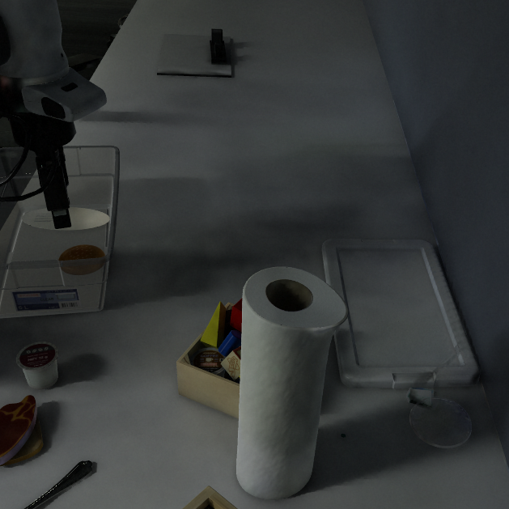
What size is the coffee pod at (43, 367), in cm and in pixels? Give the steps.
True size ≈ 6.1 cm
Endpoints: (31, 344), (52, 385)
Size in the image = sqrt((52 - 31)^2 + (385 - 344)^2) = 46 px
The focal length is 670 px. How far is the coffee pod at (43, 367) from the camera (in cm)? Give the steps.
Distance = focal length * true size / size in the image = 670 * 6.1 / 46 = 88.8 cm
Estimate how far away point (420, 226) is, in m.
1.265
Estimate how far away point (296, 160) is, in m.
1.421
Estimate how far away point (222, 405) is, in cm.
85.8
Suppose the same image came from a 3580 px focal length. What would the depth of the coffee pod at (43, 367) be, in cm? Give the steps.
Distance = focal length * true size / size in the image = 3580 * 6.1 / 46 = 474.7 cm
